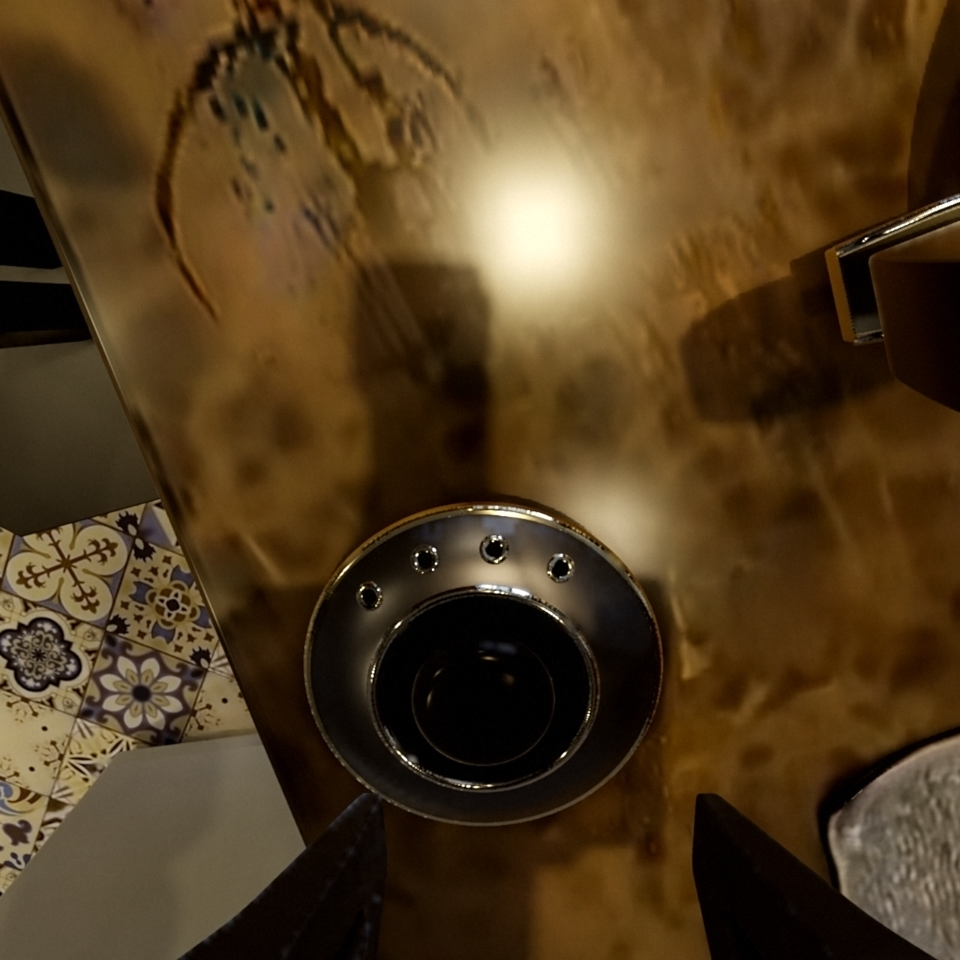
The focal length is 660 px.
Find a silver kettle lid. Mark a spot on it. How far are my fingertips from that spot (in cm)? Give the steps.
Where the fingertips would meet: pixel (537, 827), depth ≈ 10.0 cm
Silver kettle lid: pixel (535, 624), depth ≈ 14.5 cm
Forward = object depth − fingertip depth = 14.5 − 10.0 = 4.5 cm
Right of the fingertips ≈ 0.3 cm
Down from the fingertips ≈ -2.1 cm
Total distance = √(forward² + right² + down²) = √(4.5² + 0.3² + (-2.1)²) = 5.0 cm
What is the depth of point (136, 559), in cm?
121.0
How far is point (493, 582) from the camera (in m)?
0.13
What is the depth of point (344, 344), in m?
0.14
